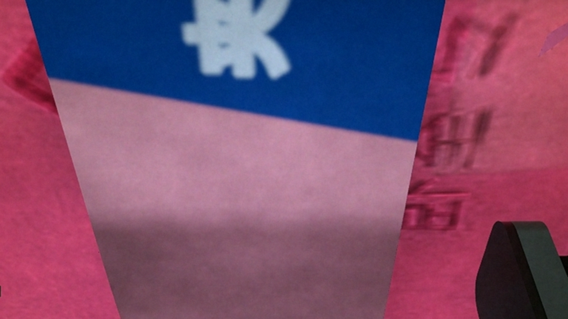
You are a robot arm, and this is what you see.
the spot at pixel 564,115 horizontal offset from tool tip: Right 76 millimeters
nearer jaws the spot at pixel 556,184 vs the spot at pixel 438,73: The spot at pixel 438,73
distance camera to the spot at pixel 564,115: 156 millimeters
